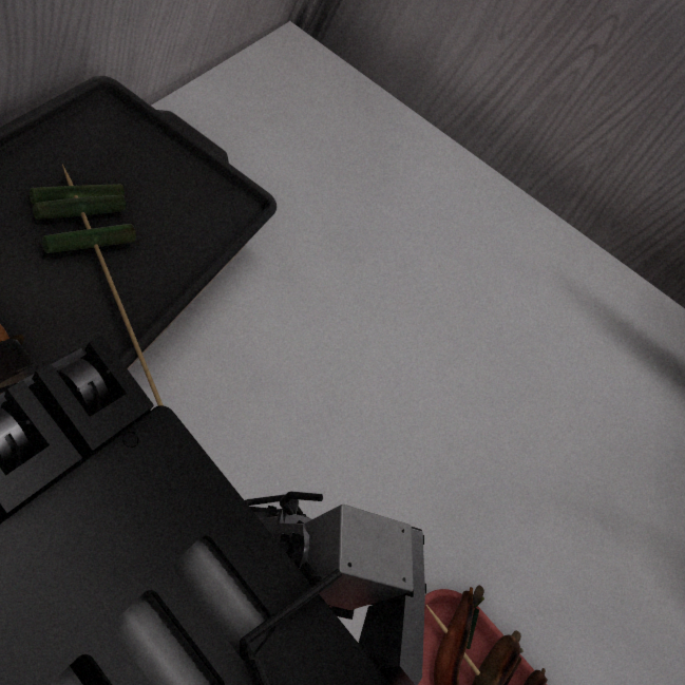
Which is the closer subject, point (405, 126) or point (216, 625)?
point (216, 625)

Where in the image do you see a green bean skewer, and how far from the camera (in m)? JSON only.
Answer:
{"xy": [62, 204], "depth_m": 0.427}

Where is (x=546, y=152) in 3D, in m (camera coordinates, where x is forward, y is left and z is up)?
(0.855, -0.252, 0.244)

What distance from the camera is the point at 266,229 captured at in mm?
608

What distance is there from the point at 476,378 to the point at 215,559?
44.5 cm

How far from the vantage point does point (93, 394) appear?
21.8 cm

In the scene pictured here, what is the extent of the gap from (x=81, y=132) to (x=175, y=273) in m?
0.143

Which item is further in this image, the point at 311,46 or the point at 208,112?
the point at 311,46

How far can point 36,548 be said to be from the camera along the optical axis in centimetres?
18.8

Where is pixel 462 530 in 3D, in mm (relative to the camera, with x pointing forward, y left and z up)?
(542, -88, -139)

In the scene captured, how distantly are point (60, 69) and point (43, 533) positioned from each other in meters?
0.417

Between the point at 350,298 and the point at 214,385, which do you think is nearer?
the point at 214,385

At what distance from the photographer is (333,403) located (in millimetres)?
544

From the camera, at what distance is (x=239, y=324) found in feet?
1.767

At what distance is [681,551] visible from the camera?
64.2cm

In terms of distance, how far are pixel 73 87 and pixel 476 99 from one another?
52.3cm

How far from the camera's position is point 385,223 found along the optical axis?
0.692 m

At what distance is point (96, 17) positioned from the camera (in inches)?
18.68
